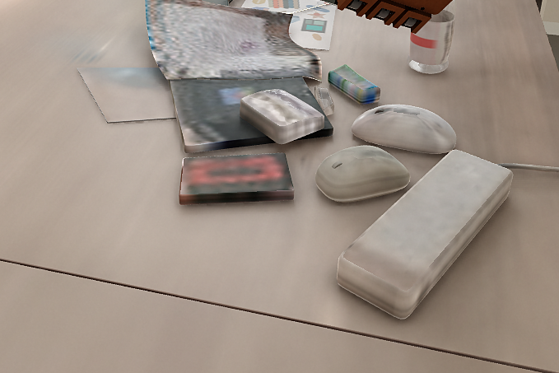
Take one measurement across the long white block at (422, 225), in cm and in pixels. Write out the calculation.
Physical span ≈ 8.1 cm
Edges: (395, 203), (458, 255)
Span in the image = √((458 - 395)² + (255 - 203)²) = 82 px
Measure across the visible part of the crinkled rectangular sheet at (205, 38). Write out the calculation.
Physical span ≈ 22.4 cm
Edges: (149, 37), (292, 40)
Span in the image = √((292 - 149)² + (40 - 37)²) = 143 px
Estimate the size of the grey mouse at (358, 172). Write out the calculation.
Physical span ≈ 9.8 cm
Edges: (316, 183), (399, 163)
Span in the image = √((399 - 316)² + (183 - 163)²) = 85 px
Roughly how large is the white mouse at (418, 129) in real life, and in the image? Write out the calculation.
Physical span ≈ 12.7 cm
Edges: (357, 117), (456, 137)
Span in the image = √((456 - 357)² + (137 - 117)²) = 101 px
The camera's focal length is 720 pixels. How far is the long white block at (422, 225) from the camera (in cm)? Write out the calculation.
Distance = focal length · physical span / span in the image = 720 · 8.1 / 82 = 71.1 cm
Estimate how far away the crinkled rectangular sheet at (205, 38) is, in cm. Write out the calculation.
Distance = focal length · physical span / span in the image = 720 · 22.4 / 143 = 112.8 cm
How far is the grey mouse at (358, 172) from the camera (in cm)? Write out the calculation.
Distance = focal length · physical span / span in the image = 720 · 9.8 / 85 = 83.0 cm
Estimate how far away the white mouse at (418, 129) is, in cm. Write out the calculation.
Distance = focal length · physical span / span in the image = 720 · 12.7 / 101 = 90.5 cm
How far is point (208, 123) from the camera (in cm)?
90.2
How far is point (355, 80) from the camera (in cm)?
100.0
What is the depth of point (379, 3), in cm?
78.6
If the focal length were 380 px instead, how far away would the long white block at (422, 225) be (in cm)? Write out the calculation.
Distance = focal length · physical span / span in the image = 380 · 8.1 / 82 = 37.5 cm
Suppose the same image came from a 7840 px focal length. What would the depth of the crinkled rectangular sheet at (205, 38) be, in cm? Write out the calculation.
Distance = focal length · physical span / span in the image = 7840 · 22.4 / 143 = 1228.1 cm
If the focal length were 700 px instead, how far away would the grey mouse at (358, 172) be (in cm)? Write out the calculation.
Distance = focal length · physical span / span in the image = 700 · 9.8 / 85 = 80.7 cm
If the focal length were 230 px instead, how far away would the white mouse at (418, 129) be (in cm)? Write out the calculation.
Distance = focal length · physical span / span in the image = 230 · 12.7 / 101 = 28.9 cm
